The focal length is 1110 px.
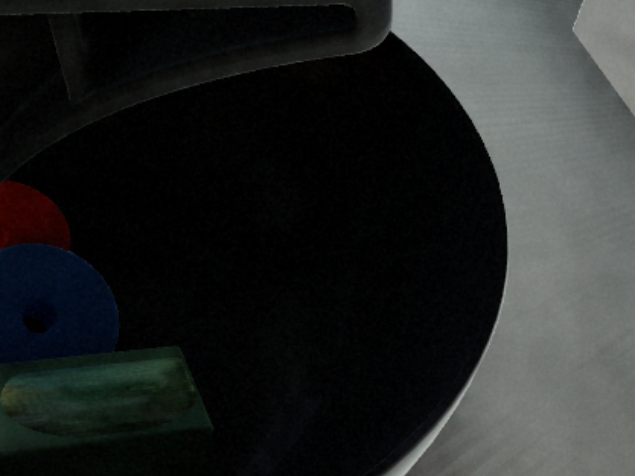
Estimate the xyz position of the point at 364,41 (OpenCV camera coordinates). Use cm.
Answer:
(0.5, -2.1, 12.0)

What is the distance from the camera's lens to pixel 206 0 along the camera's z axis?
0.382 feet

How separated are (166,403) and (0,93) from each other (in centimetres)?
7.7

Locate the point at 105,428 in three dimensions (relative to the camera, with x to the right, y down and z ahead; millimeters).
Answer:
(-38, 34, 197)

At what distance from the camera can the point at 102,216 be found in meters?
0.288

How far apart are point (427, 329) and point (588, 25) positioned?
84mm

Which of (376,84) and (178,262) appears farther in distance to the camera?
(178,262)

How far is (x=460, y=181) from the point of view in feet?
0.780

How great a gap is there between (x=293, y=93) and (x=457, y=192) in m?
0.059

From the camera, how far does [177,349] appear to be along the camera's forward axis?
229mm

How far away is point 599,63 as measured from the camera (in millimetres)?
258

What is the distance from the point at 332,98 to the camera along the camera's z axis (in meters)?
0.271

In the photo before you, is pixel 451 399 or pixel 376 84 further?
pixel 376 84

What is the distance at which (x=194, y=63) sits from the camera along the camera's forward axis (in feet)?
0.410

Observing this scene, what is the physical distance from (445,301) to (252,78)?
3.34 inches

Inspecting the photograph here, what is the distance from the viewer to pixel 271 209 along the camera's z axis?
0.283 meters

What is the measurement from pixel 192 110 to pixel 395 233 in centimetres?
6.7

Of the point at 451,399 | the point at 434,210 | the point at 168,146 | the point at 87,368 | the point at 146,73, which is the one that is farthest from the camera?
the point at 168,146

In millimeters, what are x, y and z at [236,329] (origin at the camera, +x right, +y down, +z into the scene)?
(-20, 22, 270)

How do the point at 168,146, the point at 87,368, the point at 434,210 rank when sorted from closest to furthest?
the point at 87,368, the point at 434,210, the point at 168,146

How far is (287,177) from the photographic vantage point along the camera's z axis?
0.281 m

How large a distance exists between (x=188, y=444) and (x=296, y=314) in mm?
78
